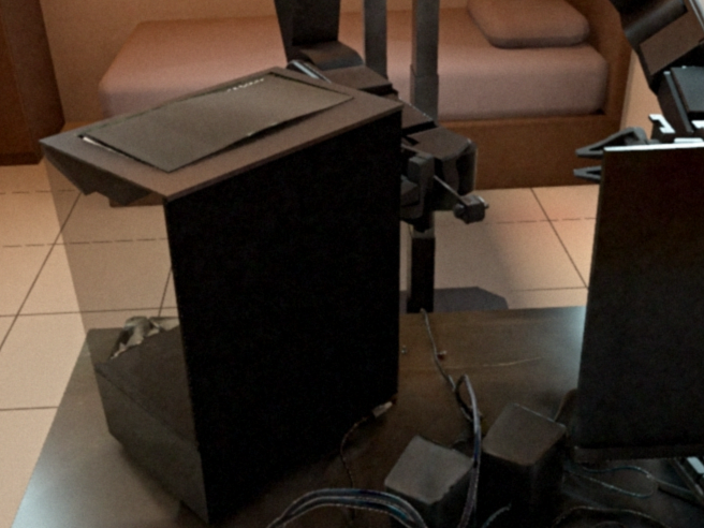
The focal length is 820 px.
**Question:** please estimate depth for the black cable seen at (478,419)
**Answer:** Somewhere near 76.2 cm.

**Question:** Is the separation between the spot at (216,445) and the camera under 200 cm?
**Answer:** yes

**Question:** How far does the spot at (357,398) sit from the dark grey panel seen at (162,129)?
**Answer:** Straight line: 38.9 cm.

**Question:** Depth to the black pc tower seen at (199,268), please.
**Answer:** Somewhere near 71.2 cm.

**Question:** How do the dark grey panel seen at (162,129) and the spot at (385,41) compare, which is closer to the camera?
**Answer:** Pretty sure it's the dark grey panel seen at (162,129).

